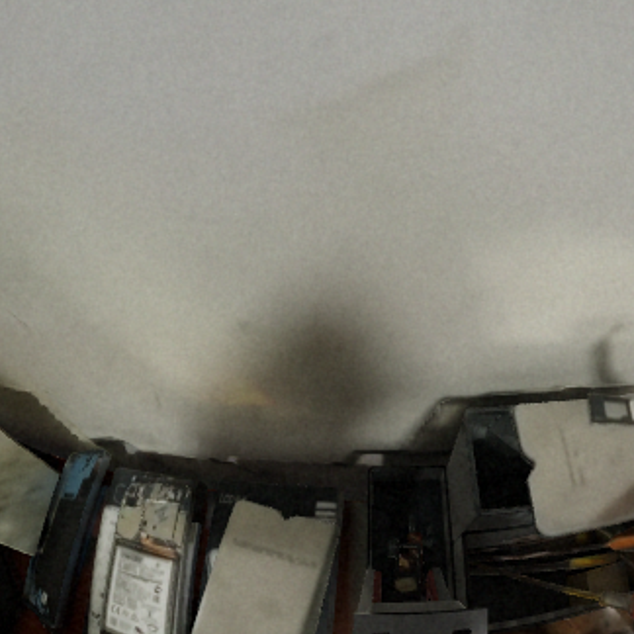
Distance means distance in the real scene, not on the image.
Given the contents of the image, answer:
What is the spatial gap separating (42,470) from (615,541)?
16.43 inches

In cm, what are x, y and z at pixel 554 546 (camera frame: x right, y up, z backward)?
(14.9, -15.3, -16.1)

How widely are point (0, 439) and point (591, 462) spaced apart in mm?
383

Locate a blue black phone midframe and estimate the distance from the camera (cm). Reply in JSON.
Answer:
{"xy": [53, 552], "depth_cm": 20.4}

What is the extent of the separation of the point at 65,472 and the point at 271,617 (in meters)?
0.240

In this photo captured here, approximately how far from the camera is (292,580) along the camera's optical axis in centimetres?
16.7

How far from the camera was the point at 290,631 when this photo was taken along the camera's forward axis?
0.475 feet

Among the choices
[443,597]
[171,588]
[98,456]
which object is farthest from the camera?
[98,456]

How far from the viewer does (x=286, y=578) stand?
16.9 cm

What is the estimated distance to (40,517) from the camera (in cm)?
21.6

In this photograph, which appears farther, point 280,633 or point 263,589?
point 263,589

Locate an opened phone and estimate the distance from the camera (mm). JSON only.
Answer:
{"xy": [147, 517], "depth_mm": 206}

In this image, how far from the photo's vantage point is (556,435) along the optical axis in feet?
0.425

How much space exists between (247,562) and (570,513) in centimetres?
17.9

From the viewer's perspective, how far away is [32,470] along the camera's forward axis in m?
0.220

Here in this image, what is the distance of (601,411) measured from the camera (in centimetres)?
13.0

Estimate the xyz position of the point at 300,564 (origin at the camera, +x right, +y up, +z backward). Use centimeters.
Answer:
(-1.6, -14.2, -17.4)

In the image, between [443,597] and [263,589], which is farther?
[263,589]

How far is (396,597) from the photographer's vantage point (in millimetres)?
162
